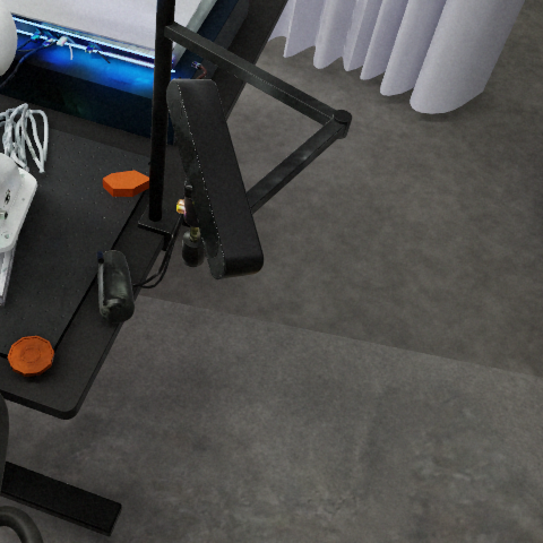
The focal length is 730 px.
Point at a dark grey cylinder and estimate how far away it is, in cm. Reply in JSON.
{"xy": [112, 299], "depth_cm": 105.5}
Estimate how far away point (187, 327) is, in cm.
199.3
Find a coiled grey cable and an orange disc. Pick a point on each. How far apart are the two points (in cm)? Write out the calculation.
Coiled grey cable: at (25, 113), depth ≈ 129.6 cm
Orange disc: at (31, 354), depth ≈ 102.1 cm
Difference across the image ≈ 40.4 cm
Depth difference = 129.6 - 102.1 = 27.5 cm
Total distance = √(difference across the image² + depth difference²) = √(40.4² + 27.5²) = 48.9 cm
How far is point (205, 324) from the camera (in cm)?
200.5
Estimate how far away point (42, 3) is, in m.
1.35
